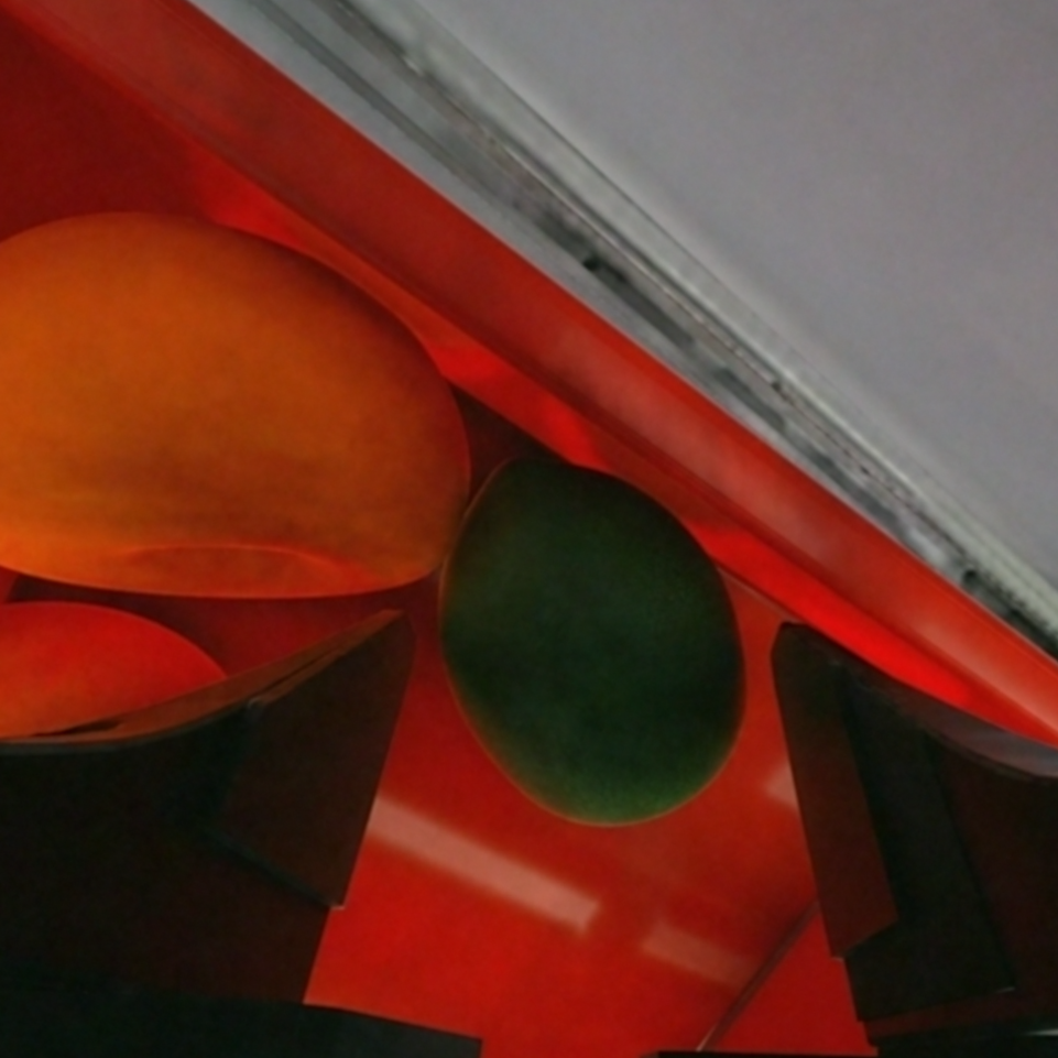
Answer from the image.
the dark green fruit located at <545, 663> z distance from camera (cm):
11.6
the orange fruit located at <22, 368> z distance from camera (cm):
7.8
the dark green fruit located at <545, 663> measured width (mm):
63
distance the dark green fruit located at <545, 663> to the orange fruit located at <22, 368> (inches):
3.2
